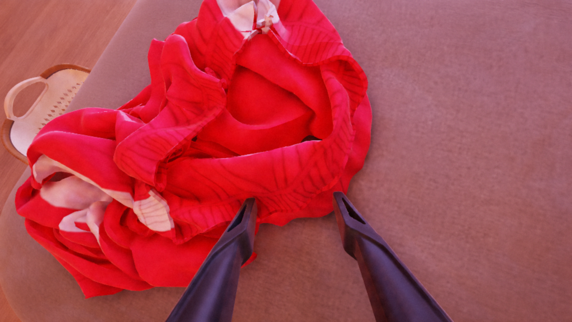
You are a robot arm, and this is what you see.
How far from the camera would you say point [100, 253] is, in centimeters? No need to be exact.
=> around 11 centimeters
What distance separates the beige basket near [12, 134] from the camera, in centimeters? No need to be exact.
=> around 42 centimeters
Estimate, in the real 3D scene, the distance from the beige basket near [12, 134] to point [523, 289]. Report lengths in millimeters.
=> around 806 millimeters
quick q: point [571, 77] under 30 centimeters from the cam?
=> yes
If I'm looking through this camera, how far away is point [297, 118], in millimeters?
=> around 109 millimeters
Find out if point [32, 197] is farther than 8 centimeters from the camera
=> yes
